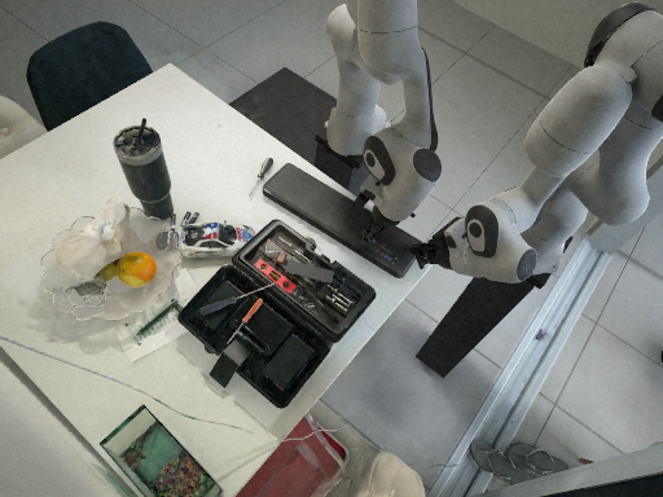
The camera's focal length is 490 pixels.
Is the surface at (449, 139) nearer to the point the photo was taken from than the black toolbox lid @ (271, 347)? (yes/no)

No

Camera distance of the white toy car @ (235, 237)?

Roughly 48.4 inches from the viewpoint.

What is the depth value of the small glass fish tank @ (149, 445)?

Its depth is about 39.3 inches.

